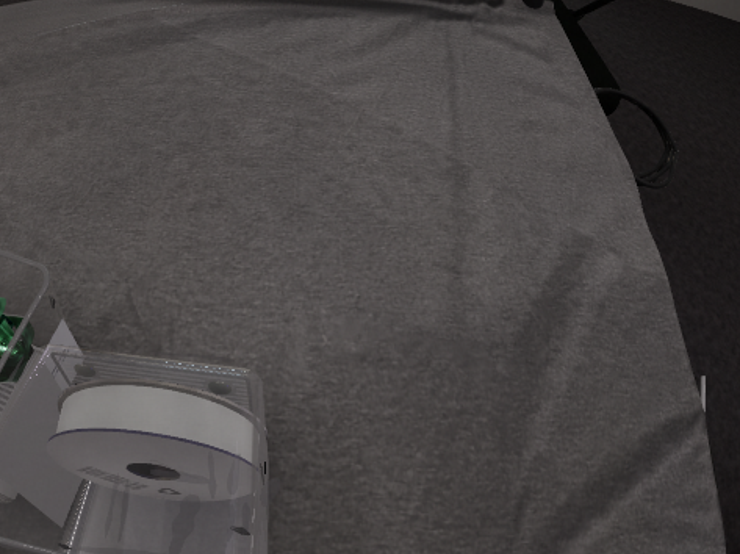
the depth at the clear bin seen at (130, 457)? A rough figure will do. I'd say 15 centimeters.
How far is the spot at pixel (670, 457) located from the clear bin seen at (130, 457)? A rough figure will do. Straight line: 26 centimeters.
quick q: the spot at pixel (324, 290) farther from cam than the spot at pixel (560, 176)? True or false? False
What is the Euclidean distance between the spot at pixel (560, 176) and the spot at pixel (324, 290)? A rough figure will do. The distance is about 18 centimeters.
